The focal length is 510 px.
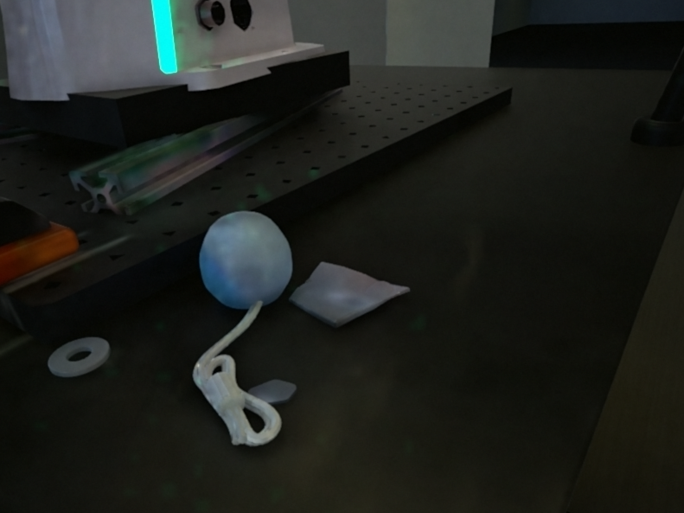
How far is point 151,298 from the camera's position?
197 mm

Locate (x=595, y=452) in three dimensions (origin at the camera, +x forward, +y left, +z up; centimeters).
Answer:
(109.8, -53.1, -41.4)

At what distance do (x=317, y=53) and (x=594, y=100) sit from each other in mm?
270

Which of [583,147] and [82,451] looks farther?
[583,147]

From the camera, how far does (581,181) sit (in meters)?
0.296

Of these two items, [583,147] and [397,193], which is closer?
[397,193]

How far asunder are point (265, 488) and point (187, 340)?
6.9 centimetres

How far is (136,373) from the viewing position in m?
0.156

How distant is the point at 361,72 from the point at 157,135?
53.7 cm

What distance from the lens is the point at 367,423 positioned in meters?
0.134

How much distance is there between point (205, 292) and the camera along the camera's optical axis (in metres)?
0.199

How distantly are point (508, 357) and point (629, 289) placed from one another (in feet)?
0.215

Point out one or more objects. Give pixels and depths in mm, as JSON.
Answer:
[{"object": "washer", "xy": [100, 345], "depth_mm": 165}, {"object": "pale blue ball", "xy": [227, 258], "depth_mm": 174}]

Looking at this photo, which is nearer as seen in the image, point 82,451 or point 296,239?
point 82,451

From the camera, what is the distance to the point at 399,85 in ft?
1.749

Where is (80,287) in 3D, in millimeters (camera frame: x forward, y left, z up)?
(171, 89, -11)

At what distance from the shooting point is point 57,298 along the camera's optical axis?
0.164 meters

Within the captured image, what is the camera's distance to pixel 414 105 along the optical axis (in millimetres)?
431
